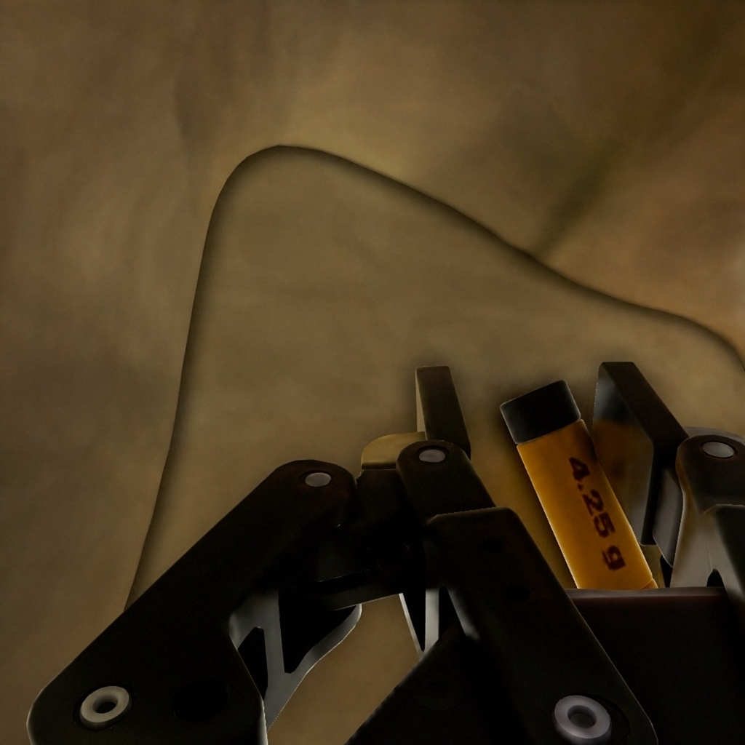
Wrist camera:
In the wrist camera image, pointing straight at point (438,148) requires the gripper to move up.
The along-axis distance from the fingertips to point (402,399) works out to 10 mm.
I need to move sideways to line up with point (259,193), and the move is 60 mm left.
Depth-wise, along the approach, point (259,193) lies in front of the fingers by 34 mm.
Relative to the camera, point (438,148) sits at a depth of 164 mm.
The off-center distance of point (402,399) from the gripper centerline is 26 mm left.
